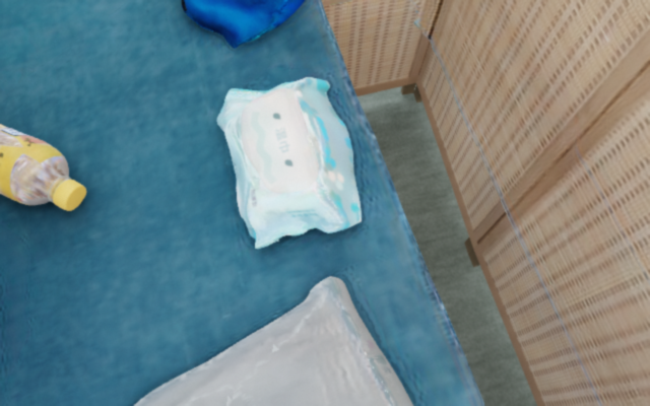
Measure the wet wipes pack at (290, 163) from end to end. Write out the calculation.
True size ≈ 16.0 cm
Endpoints: (274, 87), (306, 231)
Size in the image = √((306 − 274)² + (231 − 87)²) = 148 px
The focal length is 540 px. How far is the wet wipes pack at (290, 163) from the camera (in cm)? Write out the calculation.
Distance from the camera = focal length × true size ÷ size in the image = 540 × 16.0 ÷ 148 = 58.4 cm
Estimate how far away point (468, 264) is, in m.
1.32
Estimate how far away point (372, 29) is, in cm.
122.6
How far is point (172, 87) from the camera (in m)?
0.66
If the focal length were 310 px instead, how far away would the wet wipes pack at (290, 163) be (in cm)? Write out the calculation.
Distance from the camera = focal length × true size ÷ size in the image = 310 × 16.0 ÷ 148 = 33.5 cm
